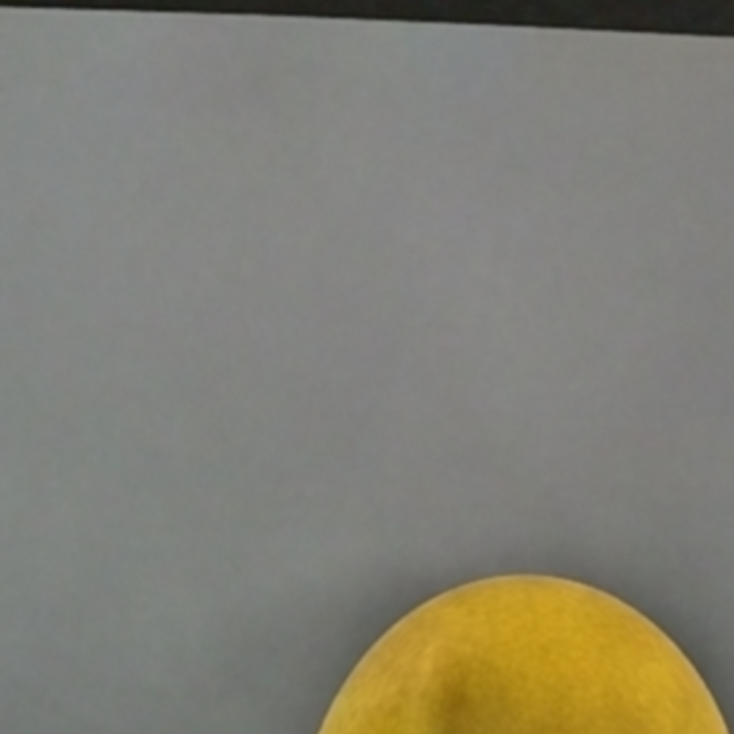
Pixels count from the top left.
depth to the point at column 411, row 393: 22 cm.
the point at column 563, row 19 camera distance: 55 cm.
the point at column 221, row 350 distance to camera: 23 cm.
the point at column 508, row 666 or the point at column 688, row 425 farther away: The point at column 688, row 425.
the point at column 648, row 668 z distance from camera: 15 cm.
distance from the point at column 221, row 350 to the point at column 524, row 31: 12 cm.
